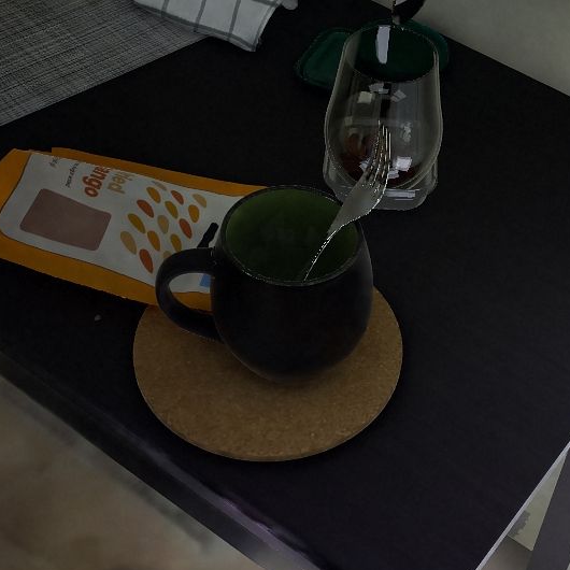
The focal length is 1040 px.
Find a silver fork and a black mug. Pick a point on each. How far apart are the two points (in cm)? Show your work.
Silver fork: at (359, 198), depth: about 64.3 cm
Black mug: at (259, 304), depth: about 61.8 cm
Difference across the image: about 8.8 cm
Depth difference = 64.3 - 61.8 = 2.5 cm
Total distance = sqrt(difference across the image^2 + depth difference^2) = sqrt(8.8^2 + 2.5^2) = 9.1 cm
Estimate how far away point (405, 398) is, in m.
0.708
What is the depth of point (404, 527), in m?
0.644
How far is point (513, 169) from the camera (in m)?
0.871
